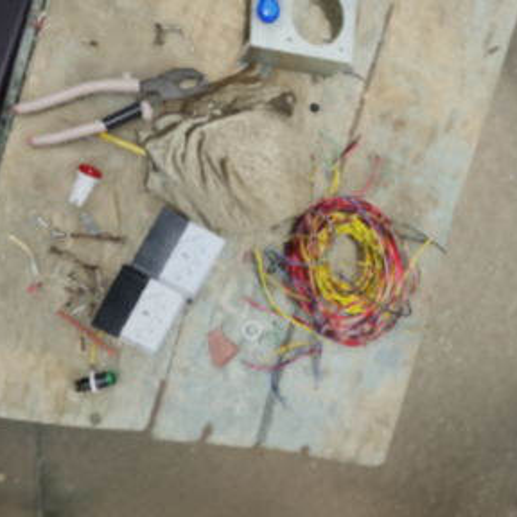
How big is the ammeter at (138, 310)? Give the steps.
Real span ≈ 8.9 cm
Edge pixels: (107, 294), (171, 328)
Span in pixels = √((171 - 107)² + (328 - 294)²) = 72 px
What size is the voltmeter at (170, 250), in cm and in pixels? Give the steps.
Real span ≈ 8.8 cm
Edge pixels: (146, 237), (208, 272)
Span in pixels = √((208 - 146)² + (272 - 237)²) = 71 px
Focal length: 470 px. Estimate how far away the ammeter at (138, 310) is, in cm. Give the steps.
Depth = focal length × real span / span in pixels = 470 × 8.9 / 72 = 58.1 cm
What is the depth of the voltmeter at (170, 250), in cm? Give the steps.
Depth = focal length × real span / span in pixels = 470 × 8.8 / 71 = 58.3 cm
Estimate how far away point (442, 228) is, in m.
0.77
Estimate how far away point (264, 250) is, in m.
0.66
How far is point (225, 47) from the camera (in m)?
0.61
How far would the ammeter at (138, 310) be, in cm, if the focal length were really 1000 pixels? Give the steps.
Depth = focal length × real span / span in pixels = 1000 × 8.9 / 72 = 123.6 cm
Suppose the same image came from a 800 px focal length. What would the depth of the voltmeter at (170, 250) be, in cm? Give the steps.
Depth = focal length × real span / span in pixels = 800 × 8.8 / 71 = 99.2 cm
